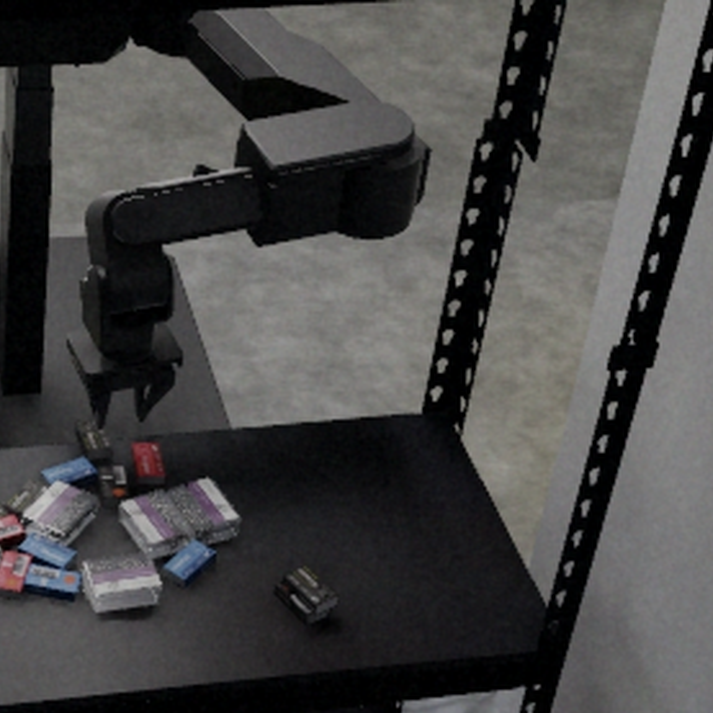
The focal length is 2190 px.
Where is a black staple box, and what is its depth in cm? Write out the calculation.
Location: (299, 580)
Edge pixels: (289, 571), (329, 607)
Size in the image = sqrt((329 - 289)^2 + (607 - 571)^2) = 54 px
Real size ≈ 5.3 cm
Distance = focal length * real size / size in the image = 2190 * 5.3 / 54 = 214.9 cm
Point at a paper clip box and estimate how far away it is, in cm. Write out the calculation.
Location: (155, 536)
Edge pixels: (135, 496), (177, 552)
Size in the image = sqrt((177 - 135)^2 + (552 - 496)^2) = 70 px
Real size ≈ 7.2 cm
Distance = focal length * real size / size in the image = 2190 * 7.2 / 70 = 225.3 cm
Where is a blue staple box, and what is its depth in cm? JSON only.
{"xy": [176, 567], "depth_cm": 211.1}
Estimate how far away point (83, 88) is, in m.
3.879
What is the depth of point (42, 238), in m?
2.666
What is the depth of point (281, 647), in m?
2.054
